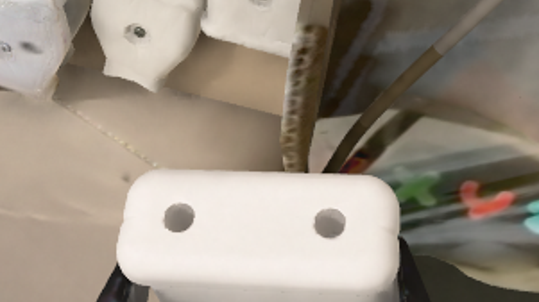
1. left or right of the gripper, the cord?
Right
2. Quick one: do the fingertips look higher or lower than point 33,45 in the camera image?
Lower
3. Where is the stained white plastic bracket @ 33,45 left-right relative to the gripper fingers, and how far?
Left: 8.2 centimeters
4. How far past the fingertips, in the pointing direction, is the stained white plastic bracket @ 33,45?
Around 11.7 centimeters
